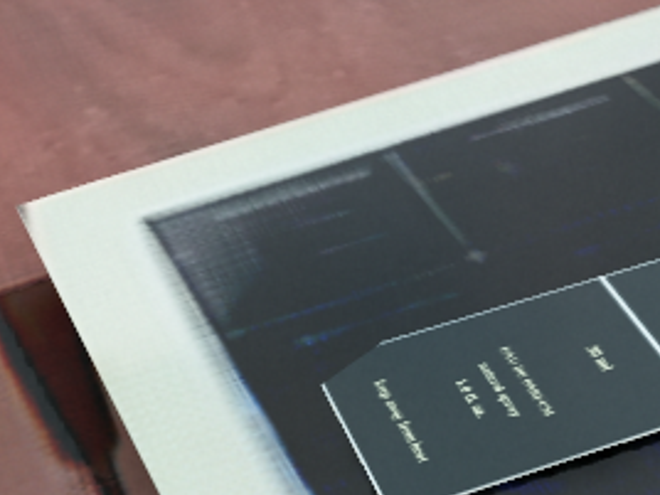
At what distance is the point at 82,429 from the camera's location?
0.199 meters

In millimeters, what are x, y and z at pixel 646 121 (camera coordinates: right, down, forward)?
(48, -19, 224)

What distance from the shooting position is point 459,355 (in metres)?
0.188

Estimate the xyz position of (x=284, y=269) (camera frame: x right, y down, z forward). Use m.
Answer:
(-0.006, 0.003, 0.202)

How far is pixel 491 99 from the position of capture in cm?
23.0

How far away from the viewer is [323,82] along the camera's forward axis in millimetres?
269

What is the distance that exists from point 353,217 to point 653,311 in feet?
0.148

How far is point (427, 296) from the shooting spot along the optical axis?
197mm

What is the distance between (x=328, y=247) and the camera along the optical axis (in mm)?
205

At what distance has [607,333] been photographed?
18.9 centimetres

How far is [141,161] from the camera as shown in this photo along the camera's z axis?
254 mm

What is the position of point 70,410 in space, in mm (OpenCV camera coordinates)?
(-36, 23, 202)

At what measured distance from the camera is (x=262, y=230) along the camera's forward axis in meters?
0.209
